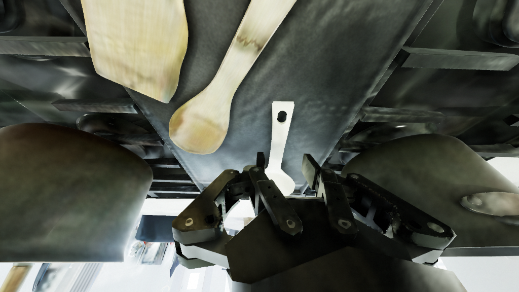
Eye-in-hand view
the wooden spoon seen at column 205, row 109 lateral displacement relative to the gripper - Left by 8.2 centimeters.
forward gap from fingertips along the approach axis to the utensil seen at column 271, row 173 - 8.1 centimeters.
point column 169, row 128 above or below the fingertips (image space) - Above.
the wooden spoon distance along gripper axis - 0.6 centimeters.
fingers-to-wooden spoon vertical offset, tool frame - Up by 5.5 centimeters.
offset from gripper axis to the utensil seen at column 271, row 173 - Left by 0.3 centimeters, then down by 6.8 centimeters.
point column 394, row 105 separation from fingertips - 18.0 centimeters.
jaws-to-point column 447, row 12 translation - Right by 13.9 centimeters, then up by 13.8 centimeters, then forward by 1.1 centimeters.
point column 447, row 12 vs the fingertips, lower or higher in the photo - Higher.
